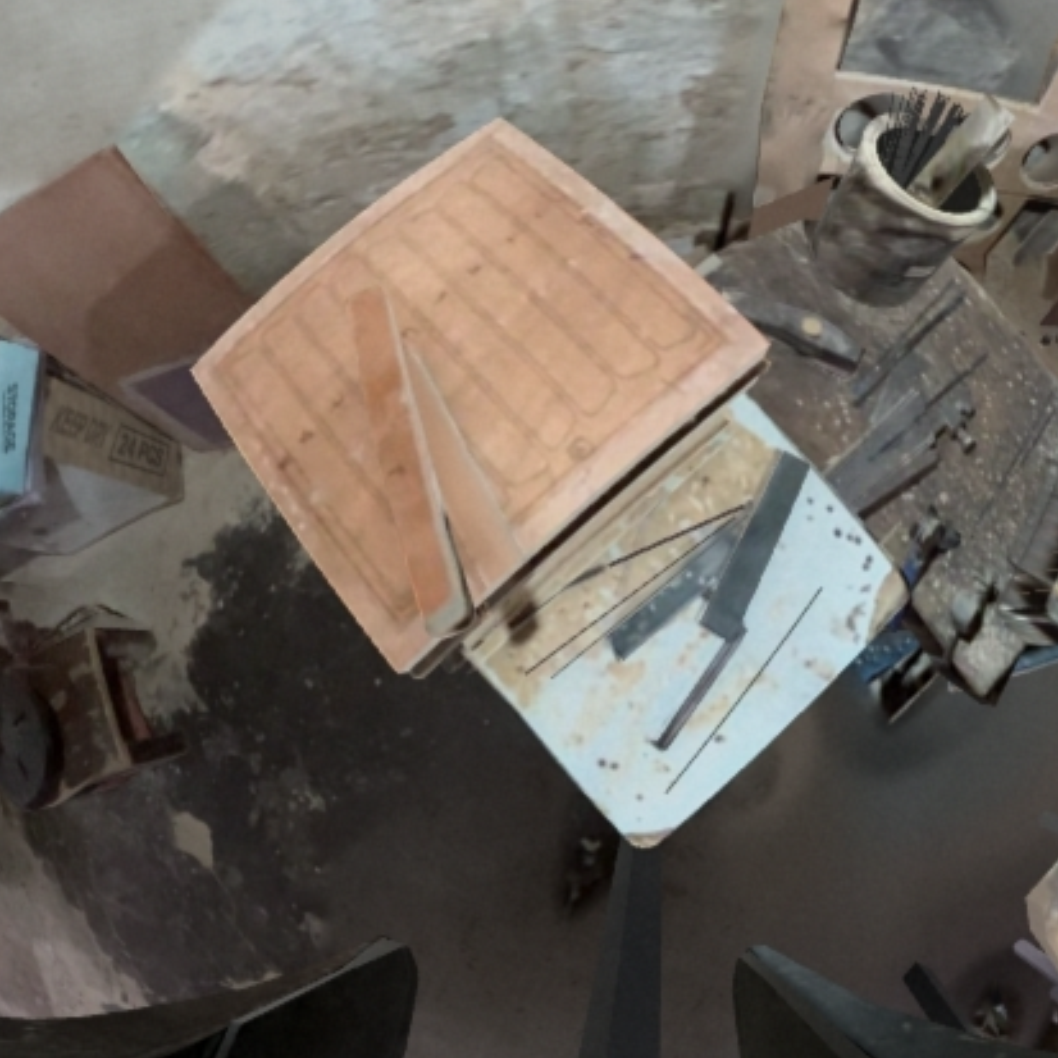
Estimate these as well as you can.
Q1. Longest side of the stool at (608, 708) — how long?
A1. 26.7cm

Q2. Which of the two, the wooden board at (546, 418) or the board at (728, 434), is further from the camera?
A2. the board

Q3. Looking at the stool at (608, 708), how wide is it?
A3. 16.8cm

